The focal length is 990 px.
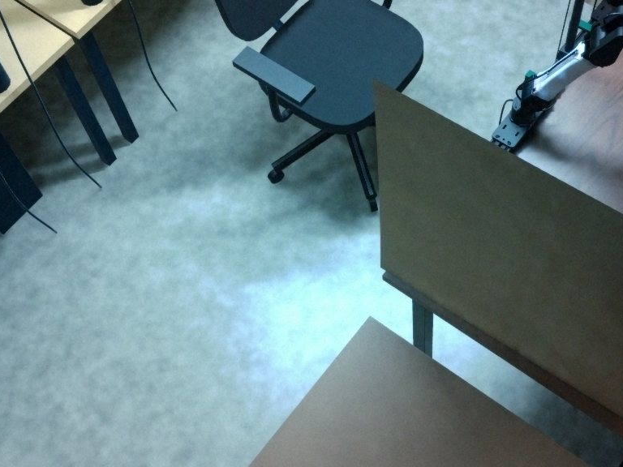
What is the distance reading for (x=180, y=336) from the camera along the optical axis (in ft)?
10.796

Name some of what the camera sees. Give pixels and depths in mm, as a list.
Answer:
- brown panel [513,276]: 2099 mm

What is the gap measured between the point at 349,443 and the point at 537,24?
2.088m

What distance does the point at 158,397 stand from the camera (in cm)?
319.7

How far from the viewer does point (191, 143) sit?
3.650 meters

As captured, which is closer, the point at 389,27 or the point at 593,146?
the point at 593,146

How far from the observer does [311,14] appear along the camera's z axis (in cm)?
326.1

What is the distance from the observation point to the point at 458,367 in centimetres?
314.1

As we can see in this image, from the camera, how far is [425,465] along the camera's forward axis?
2.265 m

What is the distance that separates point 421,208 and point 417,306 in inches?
25.56

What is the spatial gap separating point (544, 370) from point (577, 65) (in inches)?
29.33

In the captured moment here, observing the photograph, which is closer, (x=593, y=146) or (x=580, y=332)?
(x=580, y=332)

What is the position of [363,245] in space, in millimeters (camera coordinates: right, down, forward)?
(179, 40, 3381)

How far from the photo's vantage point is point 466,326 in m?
2.416

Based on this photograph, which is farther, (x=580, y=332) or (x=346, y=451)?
(x=346, y=451)

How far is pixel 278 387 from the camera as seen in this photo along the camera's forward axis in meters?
3.172

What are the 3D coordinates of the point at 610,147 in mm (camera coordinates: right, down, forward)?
(799, -229, 2612)

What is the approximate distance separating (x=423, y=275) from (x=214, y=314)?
1.119 metres
